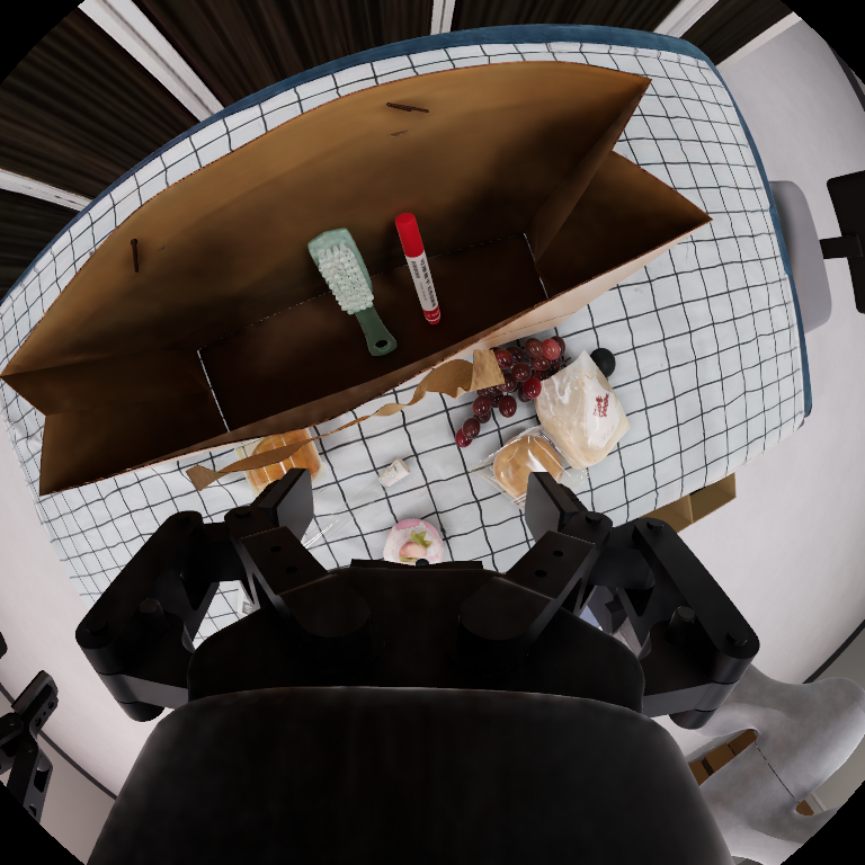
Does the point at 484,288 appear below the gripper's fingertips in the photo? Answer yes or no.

no

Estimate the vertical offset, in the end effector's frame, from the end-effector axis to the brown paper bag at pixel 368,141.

164 mm up

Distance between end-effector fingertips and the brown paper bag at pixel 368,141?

173 mm

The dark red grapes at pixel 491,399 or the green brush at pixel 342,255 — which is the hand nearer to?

the green brush

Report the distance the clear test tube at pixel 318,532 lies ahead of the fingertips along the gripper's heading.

233 mm

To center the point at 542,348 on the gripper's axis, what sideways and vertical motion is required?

121 mm to the right, then 43 mm up

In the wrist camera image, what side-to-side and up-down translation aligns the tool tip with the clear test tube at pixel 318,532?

122 mm to the left, then 162 mm down

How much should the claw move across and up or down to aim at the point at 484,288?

66 mm to the right, then 104 mm up

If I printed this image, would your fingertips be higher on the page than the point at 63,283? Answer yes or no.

no

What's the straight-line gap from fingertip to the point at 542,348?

267 mm

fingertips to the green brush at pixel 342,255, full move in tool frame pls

55 mm to the left, then 116 mm up, then 130 mm forward

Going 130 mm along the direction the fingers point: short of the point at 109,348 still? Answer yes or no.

no

